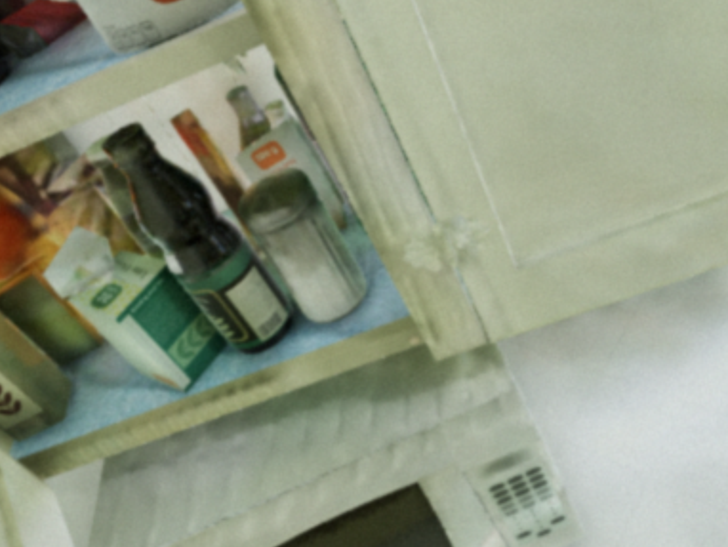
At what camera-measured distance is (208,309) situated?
60.3cm

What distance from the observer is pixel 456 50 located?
0.401 metres

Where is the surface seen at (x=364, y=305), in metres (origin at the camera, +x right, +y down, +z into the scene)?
(0.002, 0.029, 0.632)

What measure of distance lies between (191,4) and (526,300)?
329 millimetres

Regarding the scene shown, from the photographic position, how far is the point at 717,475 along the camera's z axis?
2.494 ft

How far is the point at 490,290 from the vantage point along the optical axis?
0.527 m

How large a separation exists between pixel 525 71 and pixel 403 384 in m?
0.362

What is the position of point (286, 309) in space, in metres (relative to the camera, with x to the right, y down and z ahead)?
(-0.072, 0.032, 0.641)

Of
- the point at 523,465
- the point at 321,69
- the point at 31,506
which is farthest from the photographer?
the point at 523,465

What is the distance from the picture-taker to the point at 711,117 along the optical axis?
1.447ft

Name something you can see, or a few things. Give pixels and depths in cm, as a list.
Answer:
- green white carton (143,336): 60.2 cm
- salt shaker (271,206): 55.2 cm
- dark glass bottle (170,191): 53.1 cm

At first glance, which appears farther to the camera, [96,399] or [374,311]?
[96,399]

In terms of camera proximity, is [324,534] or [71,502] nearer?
[324,534]

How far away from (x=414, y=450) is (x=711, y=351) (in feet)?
1.541

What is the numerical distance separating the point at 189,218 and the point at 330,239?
0.121 m

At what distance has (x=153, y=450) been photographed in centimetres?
75.8

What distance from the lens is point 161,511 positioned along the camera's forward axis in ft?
2.279

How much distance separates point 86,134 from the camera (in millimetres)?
784
